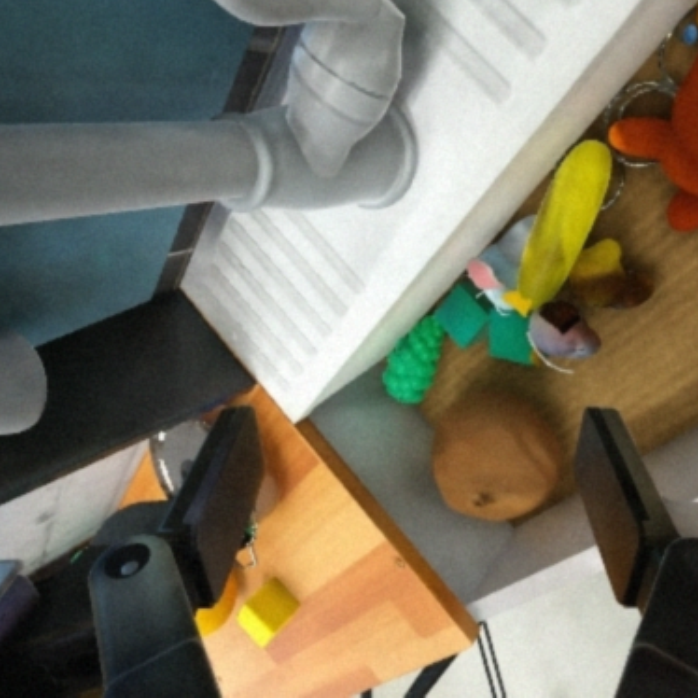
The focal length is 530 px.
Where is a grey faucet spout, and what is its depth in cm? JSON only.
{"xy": [25, 159], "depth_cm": 11.2}
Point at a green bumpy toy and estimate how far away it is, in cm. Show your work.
Position in the image: (407, 362)
Edge pixels: (401, 403), (422, 321)
Size in the image = sqrt((422 - 401)**2 + (403 - 321)**2) = 85 px
True size ~ 5.9 cm
Depth = focal length * true size / size in the image = 530 * 5.9 / 85 = 36.8 cm
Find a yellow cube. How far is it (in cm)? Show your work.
Position in the image: (275, 596)
Edge pixels: (252, 596), (282, 626)
Size in the image = sqrt((282 - 252)**2 + (626 - 596)**2) = 42 px
True size ~ 3.0 cm
Depth = focal length * true size / size in the image = 530 * 3.0 / 42 = 37.9 cm
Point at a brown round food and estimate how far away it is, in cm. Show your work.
Position in the image: (501, 454)
Edge pixels: (431, 455), (561, 455)
Size in the image = 561 - 431 = 130 px
True size ~ 7.5 cm
Depth = focal length * true size / size in the image = 530 * 7.5 / 130 = 30.6 cm
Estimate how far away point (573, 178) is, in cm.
24.8
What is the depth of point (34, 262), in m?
0.184
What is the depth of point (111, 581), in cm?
7.9
